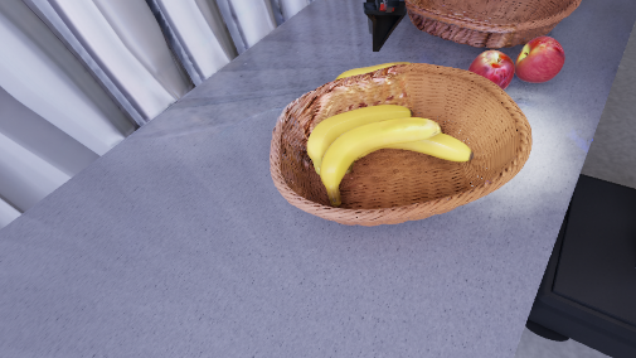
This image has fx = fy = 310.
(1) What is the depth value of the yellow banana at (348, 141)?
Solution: 45.5 cm
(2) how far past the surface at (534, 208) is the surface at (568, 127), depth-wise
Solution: 7.5 cm
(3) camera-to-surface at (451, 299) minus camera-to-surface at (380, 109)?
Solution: -16.9 cm
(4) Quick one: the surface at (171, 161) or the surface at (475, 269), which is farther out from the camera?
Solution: The surface at (171, 161)
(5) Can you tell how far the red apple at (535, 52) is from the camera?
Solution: 51.7 cm
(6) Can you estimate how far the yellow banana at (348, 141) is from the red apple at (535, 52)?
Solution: 36.7 cm
